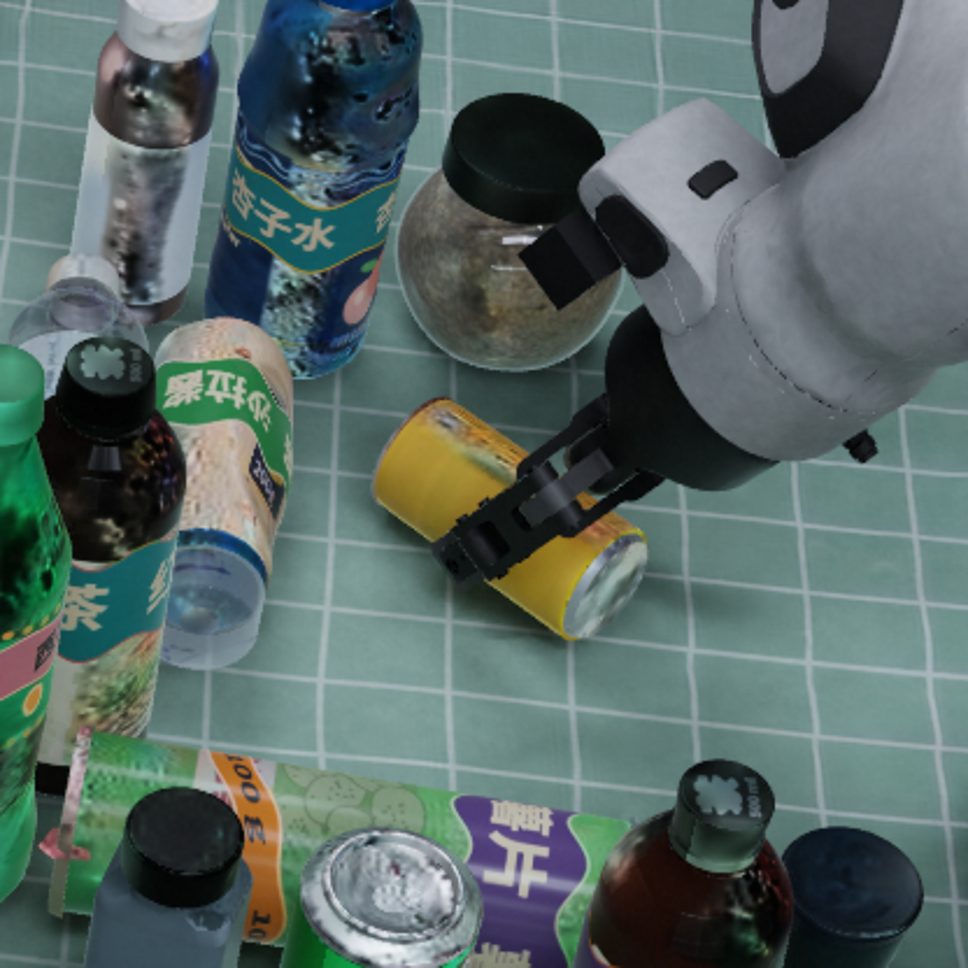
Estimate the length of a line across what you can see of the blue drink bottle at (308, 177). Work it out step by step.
True span ≈ 6.6 cm
Endpoints: (230, 162), (395, 195)
Apparent span = √((395 − 230)² + (195 − 162)²) = 168 px
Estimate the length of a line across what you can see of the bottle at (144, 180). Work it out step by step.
True span ≈ 4.8 cm
Endpoints: (81, 172), (202, 189)
Apparent span = √((202 − 81)² + (189 − 172)²) = 122 px
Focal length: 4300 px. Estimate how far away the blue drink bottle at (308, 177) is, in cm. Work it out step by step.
Depth = focal length × true span / apparent span = 4300 × 6.6 / 168 = 168.9 cm
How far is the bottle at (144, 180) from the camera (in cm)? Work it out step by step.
Depth = focal length × true span / apparent span = 4300 × 4.8 / 122 = 169.2 cm
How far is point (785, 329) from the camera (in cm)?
145.1
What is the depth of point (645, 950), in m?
1.355
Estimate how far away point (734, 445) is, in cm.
151.1
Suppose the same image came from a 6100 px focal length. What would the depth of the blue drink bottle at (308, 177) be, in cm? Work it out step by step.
Depth = focal length × true span / apparent span = 6100 × 6.6 / 168 = 239.6 cm
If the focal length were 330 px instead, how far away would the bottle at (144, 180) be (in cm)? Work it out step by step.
Depth = focal length × true span / apparent span = 330 × 4.8 / 122 = 13.0 cm
